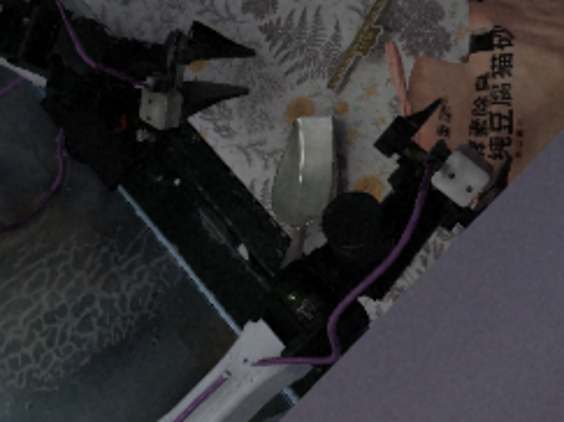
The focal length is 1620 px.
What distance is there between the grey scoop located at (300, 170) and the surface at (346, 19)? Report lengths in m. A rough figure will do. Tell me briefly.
Around 0.2 m.
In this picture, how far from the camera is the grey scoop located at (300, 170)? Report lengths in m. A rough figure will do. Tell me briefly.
Depth: 2.0 m.
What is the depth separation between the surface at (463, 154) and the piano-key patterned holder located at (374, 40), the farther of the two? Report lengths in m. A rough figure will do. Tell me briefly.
0.5 m more distance.
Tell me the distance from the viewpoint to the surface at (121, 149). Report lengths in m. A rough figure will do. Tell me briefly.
Somewhere near 2.1 m.
